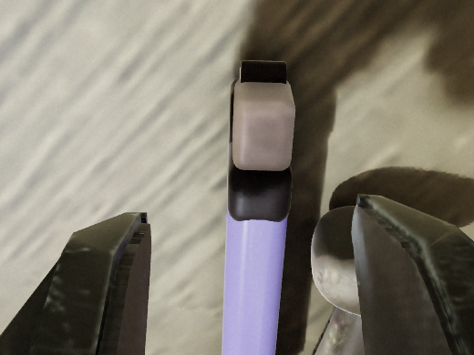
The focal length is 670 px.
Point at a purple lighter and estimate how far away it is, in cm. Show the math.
Location: (246, 291)
Opposite edges: (225, 249), (284, 251)
Apparent span = √((284 - 225)² + (251 - 249)²) = 59 px
Actual span ≈ 1.1 cm
Distance = focal length · actual span / apparent span = 670 · 1.1 / 59 = 12.5 cm
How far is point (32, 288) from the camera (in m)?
0.156
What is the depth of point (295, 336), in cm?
16.2
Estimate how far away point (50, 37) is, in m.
0.126
